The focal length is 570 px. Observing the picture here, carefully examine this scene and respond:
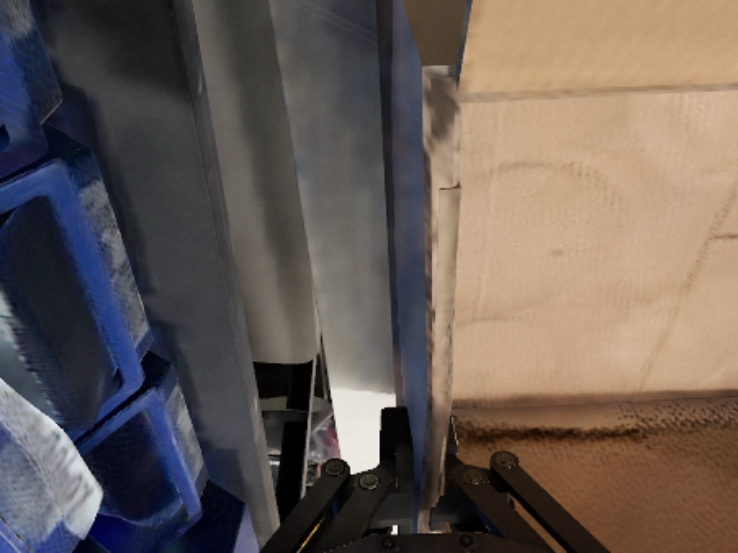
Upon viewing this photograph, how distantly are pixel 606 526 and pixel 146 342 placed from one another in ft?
0.81

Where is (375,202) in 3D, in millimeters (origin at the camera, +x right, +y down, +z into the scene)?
(3, -32, 246)

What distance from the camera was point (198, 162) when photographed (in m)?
0.26

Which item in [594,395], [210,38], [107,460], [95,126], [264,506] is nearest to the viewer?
[95,126]

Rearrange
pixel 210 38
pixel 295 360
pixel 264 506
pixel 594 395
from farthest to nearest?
pixel 295 360 > pixel 210 38 > pixel 264 506 > pixel 594 395

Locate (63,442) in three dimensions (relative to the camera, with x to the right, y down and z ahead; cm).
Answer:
(-10.4, 5.7, 20.0)

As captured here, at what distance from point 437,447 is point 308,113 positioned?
13.9 cm

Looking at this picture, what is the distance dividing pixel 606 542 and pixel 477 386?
96mm

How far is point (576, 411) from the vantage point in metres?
0.33

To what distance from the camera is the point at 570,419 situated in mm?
326

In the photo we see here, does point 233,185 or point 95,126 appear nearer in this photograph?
point 95,126

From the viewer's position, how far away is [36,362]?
227mm

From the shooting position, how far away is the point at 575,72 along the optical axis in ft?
0.21

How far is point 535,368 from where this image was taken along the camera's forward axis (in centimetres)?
30.8

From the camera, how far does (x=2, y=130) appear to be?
0.19m

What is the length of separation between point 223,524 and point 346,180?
0.882 ft

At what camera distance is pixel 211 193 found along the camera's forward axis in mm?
278

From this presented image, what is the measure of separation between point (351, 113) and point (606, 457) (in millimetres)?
228

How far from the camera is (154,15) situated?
0.22 m

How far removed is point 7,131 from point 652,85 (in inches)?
7.73

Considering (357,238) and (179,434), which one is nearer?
(357,238)

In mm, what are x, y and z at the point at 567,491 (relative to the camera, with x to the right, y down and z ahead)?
(103, 111, 298)

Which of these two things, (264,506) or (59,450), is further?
(264,506)
